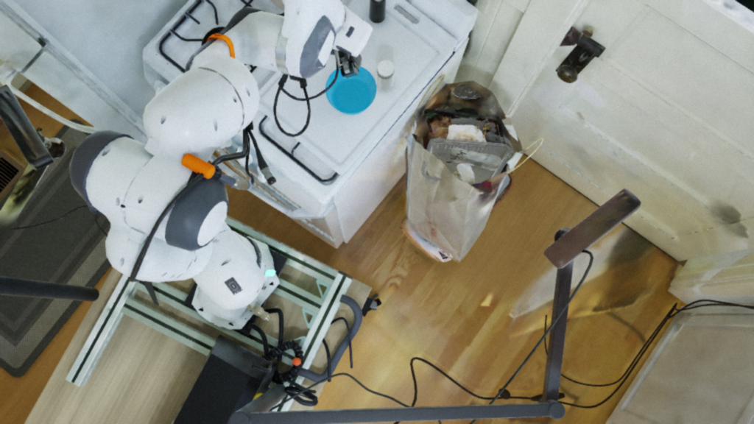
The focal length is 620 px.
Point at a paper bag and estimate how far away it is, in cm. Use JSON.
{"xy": [466, 205], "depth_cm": 157.5}
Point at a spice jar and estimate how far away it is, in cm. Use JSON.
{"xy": [385, 83], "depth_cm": 144.2}
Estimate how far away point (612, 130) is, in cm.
186.3
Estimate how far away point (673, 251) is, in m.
2.327
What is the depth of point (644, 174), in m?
1.950
